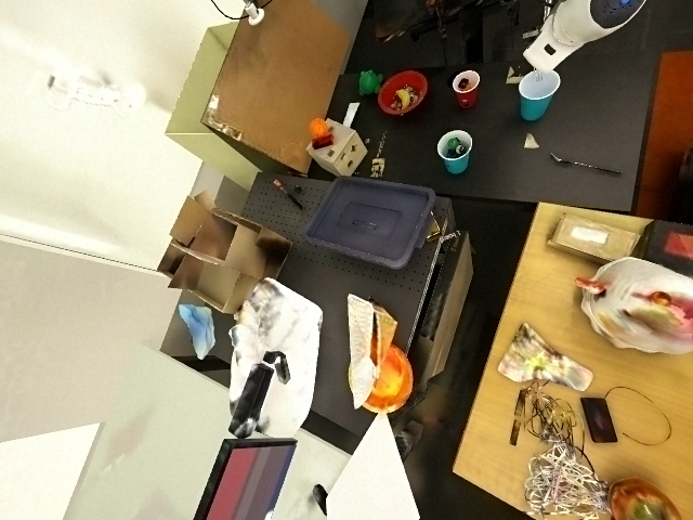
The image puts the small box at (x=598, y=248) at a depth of 29.0in.
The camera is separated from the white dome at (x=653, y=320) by 22.0in.
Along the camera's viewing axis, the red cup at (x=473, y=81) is 38.4in out.
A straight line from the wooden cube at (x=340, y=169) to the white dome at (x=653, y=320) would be 35.3in long.
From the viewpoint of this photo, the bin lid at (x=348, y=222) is 37.0in away.
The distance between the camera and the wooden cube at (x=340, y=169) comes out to 42.7in.
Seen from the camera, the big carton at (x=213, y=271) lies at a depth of 40.2in.
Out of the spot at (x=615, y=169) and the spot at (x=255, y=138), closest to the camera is the spot at (x=615, y=169).
